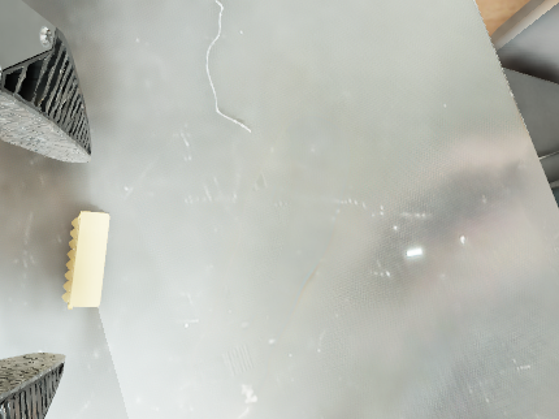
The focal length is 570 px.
Using the gripper's own axes, the move from the fingertips to the point at (258, 299) is 5.9 centimetres to the right, 1.6 centimetres down and 3.7 centimetres forward.
In the gripper's camera frame, the direction toward the point at (454, 70) is up.
From the lens, the point at (454, 70) is about 26.4 centimetres away.
Relative to the gripper, the point at (454, 70) is on the right.
